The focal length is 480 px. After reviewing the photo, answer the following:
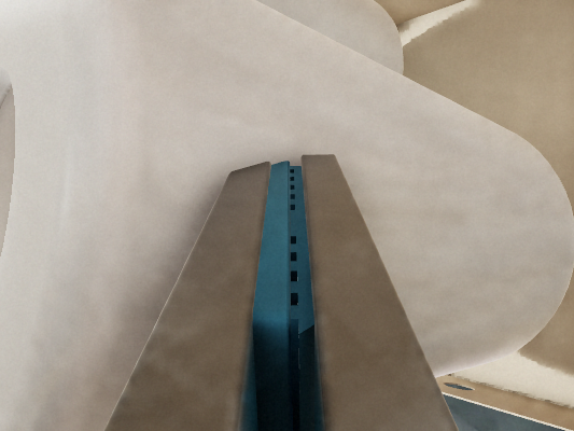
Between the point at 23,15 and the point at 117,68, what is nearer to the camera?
the point at 117,68

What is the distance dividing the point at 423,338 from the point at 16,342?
3.54 inches

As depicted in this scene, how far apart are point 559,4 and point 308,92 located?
9.69 inches

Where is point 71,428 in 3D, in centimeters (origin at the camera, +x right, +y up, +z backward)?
(-3.0, -3.0, -6.8)

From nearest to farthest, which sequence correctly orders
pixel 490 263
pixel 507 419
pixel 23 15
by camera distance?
pixel 23 15 → pixel 490 263 → pixel 507 419

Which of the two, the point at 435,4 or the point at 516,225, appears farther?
the point at 435,4

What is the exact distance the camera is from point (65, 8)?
2.70 inches

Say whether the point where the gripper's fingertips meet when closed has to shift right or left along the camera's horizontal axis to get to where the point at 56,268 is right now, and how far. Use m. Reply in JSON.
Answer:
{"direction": "left", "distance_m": 0.029}

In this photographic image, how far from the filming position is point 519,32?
0.902 ft

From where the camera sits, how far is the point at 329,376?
30mm

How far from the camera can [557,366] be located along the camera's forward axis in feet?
0.78

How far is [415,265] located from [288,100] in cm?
4.8

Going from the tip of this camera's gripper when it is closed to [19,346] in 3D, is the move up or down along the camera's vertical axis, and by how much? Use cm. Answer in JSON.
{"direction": "down", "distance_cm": 1.8}

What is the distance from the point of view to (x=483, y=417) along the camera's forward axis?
266 millimetres

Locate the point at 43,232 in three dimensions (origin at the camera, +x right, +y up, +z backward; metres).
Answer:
(-0.033, -0.002, -0.065)

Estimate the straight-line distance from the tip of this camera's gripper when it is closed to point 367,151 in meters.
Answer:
0.02

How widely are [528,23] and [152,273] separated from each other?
0.29m

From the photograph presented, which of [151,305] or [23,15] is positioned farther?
[23,15]

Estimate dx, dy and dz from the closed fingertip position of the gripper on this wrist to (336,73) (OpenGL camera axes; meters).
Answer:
(0.010, 0.030, -0.015)

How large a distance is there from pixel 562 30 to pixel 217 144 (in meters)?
0.26

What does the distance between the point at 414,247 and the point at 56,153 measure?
7.3cm

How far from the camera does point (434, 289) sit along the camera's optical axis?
113 millimetres

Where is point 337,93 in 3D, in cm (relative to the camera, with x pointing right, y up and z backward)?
(1.0, 2.5, -9.5)

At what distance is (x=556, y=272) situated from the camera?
0.542 feet

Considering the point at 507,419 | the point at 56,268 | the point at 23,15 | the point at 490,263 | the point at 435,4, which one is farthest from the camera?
the point at 435,4

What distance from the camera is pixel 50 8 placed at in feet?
0.24

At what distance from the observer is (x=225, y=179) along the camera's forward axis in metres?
0.07
